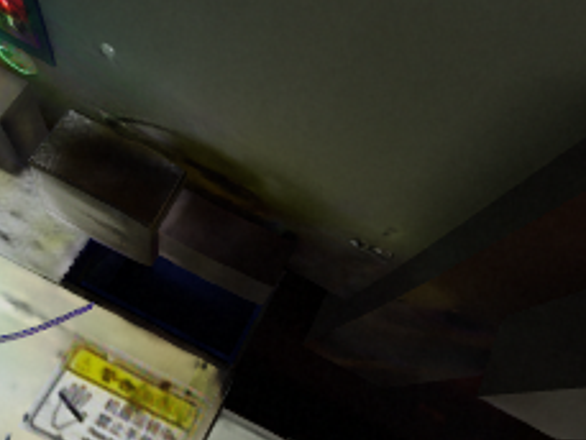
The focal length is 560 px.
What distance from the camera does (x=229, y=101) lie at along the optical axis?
226mm

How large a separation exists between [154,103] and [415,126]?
0.12 m

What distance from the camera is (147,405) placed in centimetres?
31.0

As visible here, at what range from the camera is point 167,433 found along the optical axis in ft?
1.01

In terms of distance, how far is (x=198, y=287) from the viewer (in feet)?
1.39

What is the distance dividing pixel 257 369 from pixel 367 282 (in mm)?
142

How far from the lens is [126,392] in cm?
31.1

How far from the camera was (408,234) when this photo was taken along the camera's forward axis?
252 mm

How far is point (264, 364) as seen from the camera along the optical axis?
16.60 inches

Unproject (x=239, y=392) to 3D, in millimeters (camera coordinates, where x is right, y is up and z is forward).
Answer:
(-39, -129, 411)

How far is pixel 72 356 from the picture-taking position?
0.31m

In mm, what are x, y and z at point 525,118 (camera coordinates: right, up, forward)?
(68, 29, 164)

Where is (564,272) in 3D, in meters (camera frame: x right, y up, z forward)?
(0.087, -0.017, 0.179)

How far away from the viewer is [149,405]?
0.31 m
